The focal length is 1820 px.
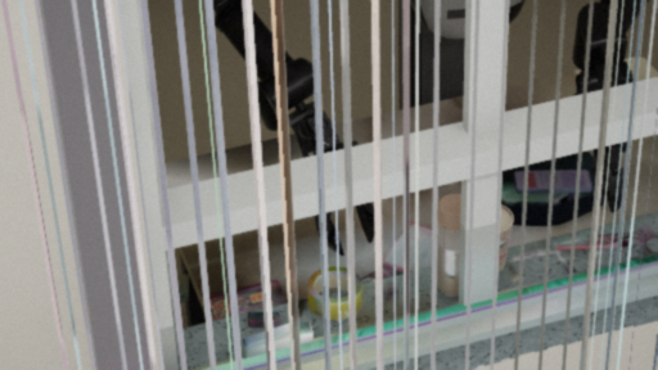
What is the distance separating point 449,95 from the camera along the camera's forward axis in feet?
13.825

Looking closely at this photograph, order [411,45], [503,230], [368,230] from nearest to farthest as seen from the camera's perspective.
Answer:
[503,230], [368,230], [411,45]

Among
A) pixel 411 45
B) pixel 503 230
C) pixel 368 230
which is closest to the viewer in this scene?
pixel 503 230

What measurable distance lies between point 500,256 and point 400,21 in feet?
2.940

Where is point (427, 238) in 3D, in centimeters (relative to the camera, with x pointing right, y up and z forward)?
(20.3, -11.0, 376.8)

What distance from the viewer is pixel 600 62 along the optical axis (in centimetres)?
334.1

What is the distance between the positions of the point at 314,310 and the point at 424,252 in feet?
1.466

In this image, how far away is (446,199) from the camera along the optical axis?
329.4 cm

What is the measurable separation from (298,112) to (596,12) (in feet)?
1.983

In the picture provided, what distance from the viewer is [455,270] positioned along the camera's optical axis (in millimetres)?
3344

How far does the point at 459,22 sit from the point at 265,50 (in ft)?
1.605

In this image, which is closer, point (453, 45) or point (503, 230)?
point (503, 230)

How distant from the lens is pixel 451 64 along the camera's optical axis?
4.160 metres

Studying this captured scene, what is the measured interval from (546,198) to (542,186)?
3.2cm

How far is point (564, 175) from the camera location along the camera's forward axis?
12.548 ft

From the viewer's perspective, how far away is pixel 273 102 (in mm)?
3475

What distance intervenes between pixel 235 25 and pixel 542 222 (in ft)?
2.564

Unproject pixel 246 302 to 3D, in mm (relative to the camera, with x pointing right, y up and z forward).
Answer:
(-165, -234, 3638)

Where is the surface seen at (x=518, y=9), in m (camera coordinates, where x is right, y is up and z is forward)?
(0.399, 0.370, 3.844)

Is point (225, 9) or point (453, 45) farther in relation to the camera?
point (453, 45)

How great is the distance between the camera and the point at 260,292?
366.0 centimetres

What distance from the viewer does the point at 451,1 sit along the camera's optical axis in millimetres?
3749
